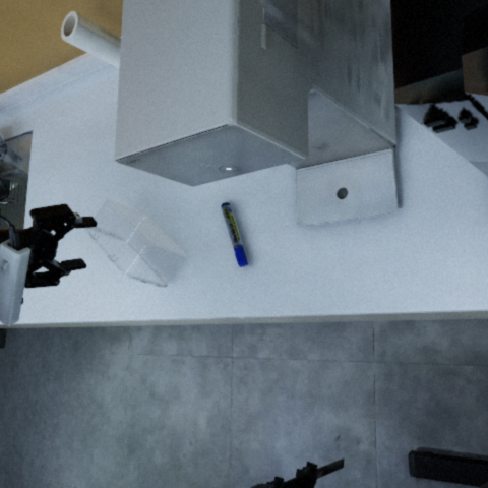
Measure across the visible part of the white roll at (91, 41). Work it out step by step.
True size ≈ 5.6 cm
Edge pixels: (87, 51), (100, 25)
Apparent size = sqrt((100 - 87)^2 + (51 - 25)^2) = 29 px
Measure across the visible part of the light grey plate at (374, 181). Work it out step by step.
True size ≈ 9.2 cm
Edge pixels: (340, 162), (348, 218)
Apparent size = sqrt((348 - 340)^2 + (218 - 162)^2) = 57 px
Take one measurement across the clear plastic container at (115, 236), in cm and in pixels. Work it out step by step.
True size ≈ 18.6 cm
Edge pixels: (99, 210), (168, 279)
Apparent size = sqrt((168 - 99)^2 + (279 - 210)^2) = 98 px
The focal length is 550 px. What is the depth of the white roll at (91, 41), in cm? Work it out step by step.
Depth = focal length * true size / apparent size = 550 * 5.6 / 29 = 106.2 cm
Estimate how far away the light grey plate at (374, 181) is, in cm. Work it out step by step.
Depth = focal length * true size / apparent size = 550 * 9.2 / 57 = 88.8 cm
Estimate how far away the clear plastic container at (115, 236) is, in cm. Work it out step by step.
Depth = focal length * true size / apparent size = 550 * 18.6 / 98 = 104.4 cm
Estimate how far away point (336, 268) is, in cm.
87.2
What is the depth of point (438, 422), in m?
1.59
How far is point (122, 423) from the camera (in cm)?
236.0
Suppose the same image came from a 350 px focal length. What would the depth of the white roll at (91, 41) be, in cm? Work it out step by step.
Depth = focal length * true size / apparent size = 350 * 5.6 / 29 = 67.6 cm
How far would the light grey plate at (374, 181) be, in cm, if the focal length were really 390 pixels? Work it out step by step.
Depth = focal length * true size / apparent size = 390 * 9.2 / 57 = 62.9 cm
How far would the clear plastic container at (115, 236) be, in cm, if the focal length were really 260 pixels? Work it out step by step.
Depth = focal length * true size / apparent size = 260 * 18.6 / 98 = 49.3 cm
